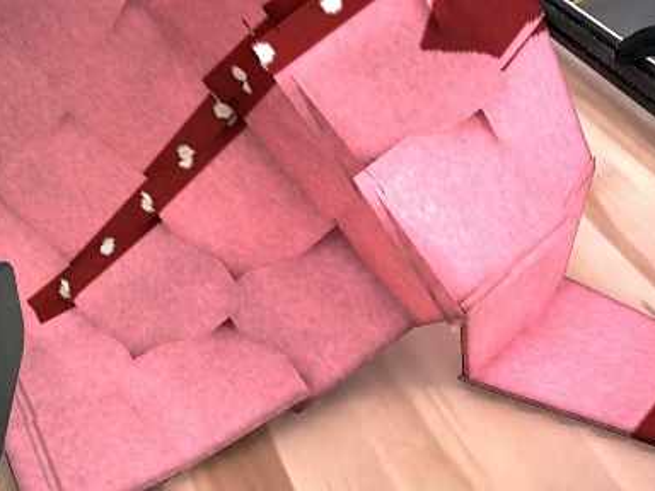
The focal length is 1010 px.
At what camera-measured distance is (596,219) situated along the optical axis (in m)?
0.603

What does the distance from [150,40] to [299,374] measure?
0.597 feet

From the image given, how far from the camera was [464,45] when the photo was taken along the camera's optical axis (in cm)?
44.2

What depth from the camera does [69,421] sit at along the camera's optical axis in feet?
1.679

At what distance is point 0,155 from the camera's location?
1.837 feet

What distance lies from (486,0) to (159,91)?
0.166 meters

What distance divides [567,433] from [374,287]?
0.115 m

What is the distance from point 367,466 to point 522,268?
118mm

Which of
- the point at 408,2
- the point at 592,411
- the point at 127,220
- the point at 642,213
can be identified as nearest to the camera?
the point at 408,2

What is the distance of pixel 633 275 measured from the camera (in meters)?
0.561

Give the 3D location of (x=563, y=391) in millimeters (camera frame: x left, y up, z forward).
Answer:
(-115, -71, 494)

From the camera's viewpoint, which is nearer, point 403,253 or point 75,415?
point 403,253

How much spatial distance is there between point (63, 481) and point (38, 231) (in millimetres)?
152

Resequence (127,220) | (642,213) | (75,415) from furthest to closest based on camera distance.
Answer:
(642,213)
(127,220)
(75,415)

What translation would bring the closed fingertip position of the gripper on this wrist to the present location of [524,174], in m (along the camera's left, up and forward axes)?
(-0.086, 0.038, 0.353)

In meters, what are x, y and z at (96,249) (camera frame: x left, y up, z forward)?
(0.129, -0.002, 0.559)

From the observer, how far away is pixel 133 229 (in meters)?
0.550

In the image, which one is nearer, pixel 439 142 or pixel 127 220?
pixel 439 142

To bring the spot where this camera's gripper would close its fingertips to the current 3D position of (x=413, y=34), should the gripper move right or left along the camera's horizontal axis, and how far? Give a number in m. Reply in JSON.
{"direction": "right", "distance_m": 0.032}

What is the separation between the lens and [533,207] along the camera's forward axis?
468mm

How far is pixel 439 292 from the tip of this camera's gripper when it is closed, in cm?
32.9

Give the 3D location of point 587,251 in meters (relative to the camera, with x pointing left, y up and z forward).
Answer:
(-0.148, -0.003, 0.581)

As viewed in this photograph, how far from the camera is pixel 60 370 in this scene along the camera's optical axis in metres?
0.535

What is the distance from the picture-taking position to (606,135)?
670 mm

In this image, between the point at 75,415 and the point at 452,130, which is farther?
the point at 75,415

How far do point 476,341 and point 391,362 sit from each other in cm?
6.3

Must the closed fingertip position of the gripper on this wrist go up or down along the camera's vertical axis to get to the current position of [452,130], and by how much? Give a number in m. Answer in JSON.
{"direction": "up", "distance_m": 0.057}
